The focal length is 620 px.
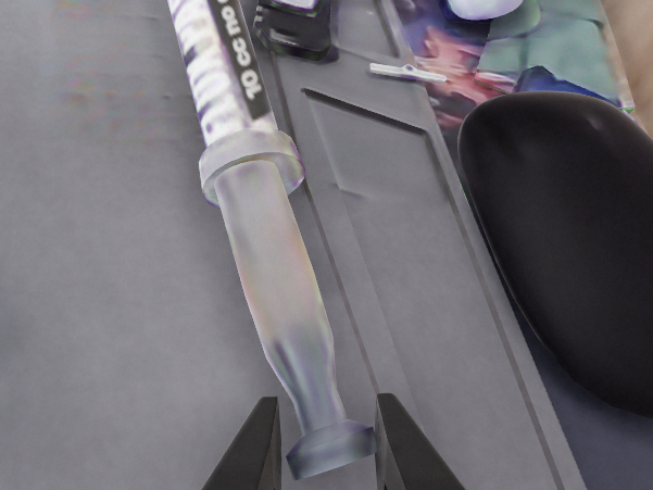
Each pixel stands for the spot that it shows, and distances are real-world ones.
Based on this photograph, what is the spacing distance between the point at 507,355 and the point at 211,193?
92 mm

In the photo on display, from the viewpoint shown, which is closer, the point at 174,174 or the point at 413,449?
the point at 413,449

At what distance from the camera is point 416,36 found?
8.90 inches

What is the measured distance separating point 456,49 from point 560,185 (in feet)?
0.275

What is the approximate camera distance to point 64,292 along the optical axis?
14.4 centimetres

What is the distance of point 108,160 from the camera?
0.539 ft

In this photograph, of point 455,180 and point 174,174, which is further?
point 455,180

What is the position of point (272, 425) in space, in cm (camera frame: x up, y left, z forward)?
(-2.8, 0.8, 9.5)

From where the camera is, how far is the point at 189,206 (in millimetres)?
164

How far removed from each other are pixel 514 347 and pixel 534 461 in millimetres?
29

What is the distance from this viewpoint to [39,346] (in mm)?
137

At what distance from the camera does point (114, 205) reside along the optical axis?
0.520 feet

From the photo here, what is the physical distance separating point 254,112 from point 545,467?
4.43 inches

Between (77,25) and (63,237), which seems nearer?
(63,237)

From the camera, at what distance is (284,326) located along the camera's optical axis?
10.9cm

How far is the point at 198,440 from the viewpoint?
0.447 feet

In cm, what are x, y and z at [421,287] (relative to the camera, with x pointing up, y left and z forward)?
(-1.2, -2.6, 17.1)

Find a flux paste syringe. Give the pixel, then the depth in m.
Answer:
(249, 143), 0.126 m

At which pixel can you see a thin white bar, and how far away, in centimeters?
[437,78], 20.6 centimeters
